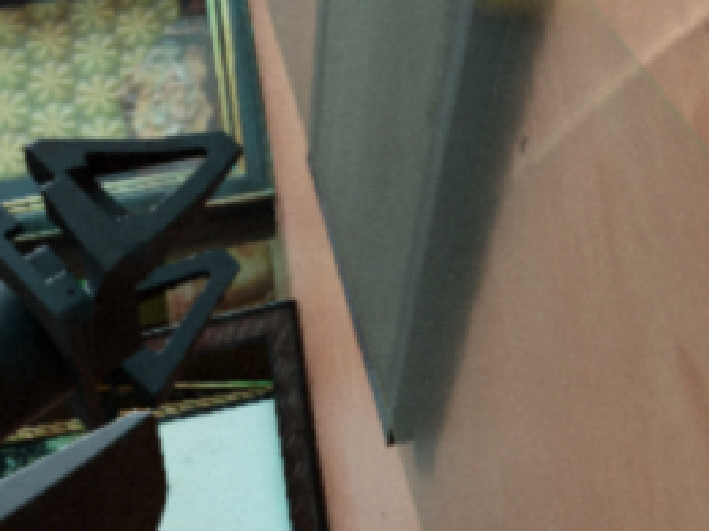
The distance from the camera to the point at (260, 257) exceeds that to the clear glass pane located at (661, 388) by 89.2 cm.
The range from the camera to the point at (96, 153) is 36.2 cm.
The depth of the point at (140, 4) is 117.2 cm.
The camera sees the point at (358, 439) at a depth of 70.6 cm.
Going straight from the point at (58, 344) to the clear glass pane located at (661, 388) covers 23.4 cm.
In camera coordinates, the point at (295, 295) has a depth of 95.0 cm.
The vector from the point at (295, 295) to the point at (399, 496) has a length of 38.7 cm.
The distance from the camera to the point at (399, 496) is 59.3 cm.
